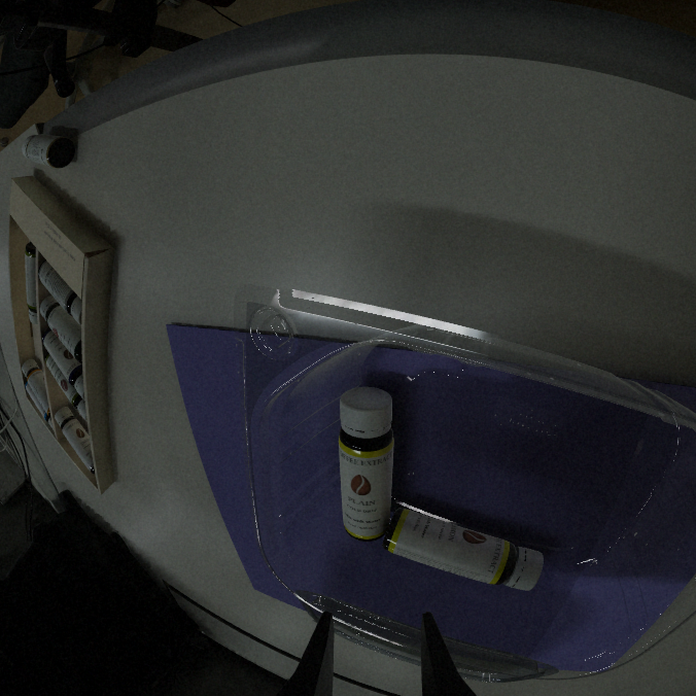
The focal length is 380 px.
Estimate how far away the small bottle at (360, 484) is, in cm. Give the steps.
Real size ~ 2.3 cm
Opposite edges: (341, 484), (392, 484)
Apparent size = 392 - 341 = 51 px
Depth = focal length * real size / apparent size = 380 * 2.3 / 51 = 17.1 cm
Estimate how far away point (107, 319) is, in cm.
22.5
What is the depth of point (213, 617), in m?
0.412
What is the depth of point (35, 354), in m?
0.320
